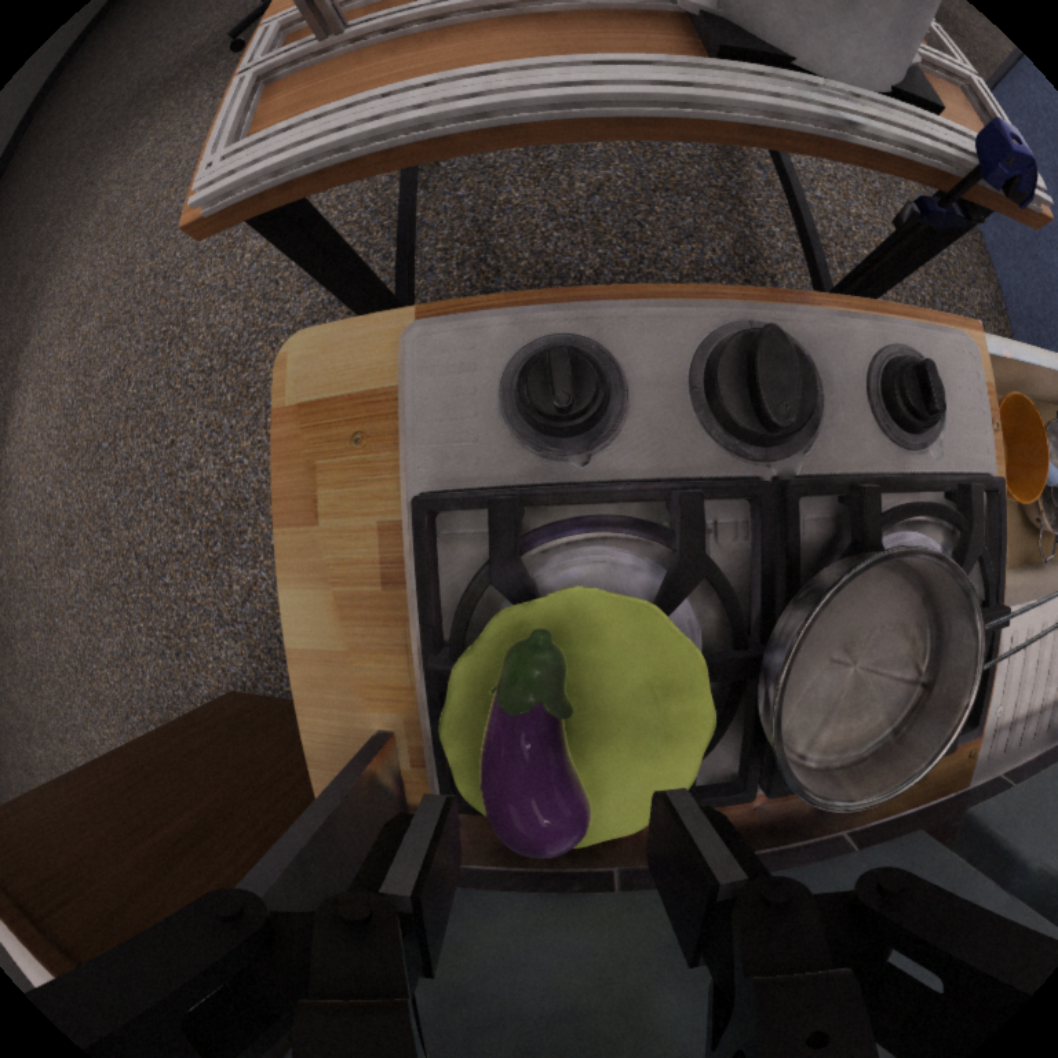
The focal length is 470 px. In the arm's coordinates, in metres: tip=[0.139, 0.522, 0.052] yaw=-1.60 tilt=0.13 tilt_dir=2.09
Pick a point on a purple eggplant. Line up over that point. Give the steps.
Purple eggplant: at (550, 820)
Going straight down, the gripper lands at: (567, 717)
Gap right in the picture ≈ -0.003 m
Gap up in the picture ≈ -0.020 m
Picture right, in the arm's axes = (cos(yaw), sin(yaw)) = (cos(-1.60), sin(-1.60)) = (-0.029, -1.000)
Picture up, in the arm's axes = (-sin(yaw), cos(yaw)) = (1.000, -0.029)
Move = gap right × picture right + gap up × picture up = -0.003 × (-0.029, -1.000) + (-0.020) × (1.000, -0.029) = (-0.020, 0.004) m
New position = tip + move = (0.139, 0.522) + (-0.020, 0.004) = (0.119, 0.526) m
Distance to move = √((-0.020)² + 0.004²) = 0.02040 m
Already lined up (within 0.02 m)? 0.02040 ≥ 0.02, so no
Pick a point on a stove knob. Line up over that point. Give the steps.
Stove knob: at (762, 386)
Going straight down, the gripper lands at: (567, 717)
Gap right in the picture ≈ 0.068 m
Gap up in the picture ≈ 0.115 m
Picture right, in the arm's axes = (cos(yaw), sin(yaw)) = (cos(-1.60), sin(-1.60)) = (-0.029, -1.000)
Picture up, in the arm's axes = (-sin(yaw), cos(yaw)) = (1.000, -0.029)
Move = gap right × picture right + gap up × picture up = 0.068 × (-0.029, -1.000) + 0.115 × (1.000, -0.029) = (0.113, -0.071) m
New position = tip + move = (0.139, 0.522) + (0.113, -0.071) = (0.252, 0.451) m
Distance to move = √(0.113² + (-0.071)²) = 0.133 m
Already lined up (within 0.02 m)? 0.133 ≥ 0.02, so no
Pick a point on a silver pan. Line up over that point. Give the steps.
Silver pan: at (854, 661)
Going straight down, the gripper lands at: (567, 717)
Gap right in the picture ≈ 0.112 m
Gap up in the picture ≈ 0.014 m
Picture right, in the arm's axes = (cos(yaw), sin(yaw)) = (cos(-1.60), sin(-1.60)) = (-0.029, -1.000)
Picture up, in the arm's axes = (-sin(yaw), cos(yaw)) = (1.000, -0.029)
Move = gap right × picture right + gap up × picture up = 0.112 × (-0.029, -1.000) + 0.014 × (1.000, -0.029) = (0.011, -0.112) m
New position = tip + move = (0.139, 0.522) + (0.011, -0.112) = (0.150, 0.410) m
Distance to move = √(0.011² + (-0.112)²) = 0.113 m
Already lined up (within 0.02 m)? 0.113 ≥ 0.02, so no
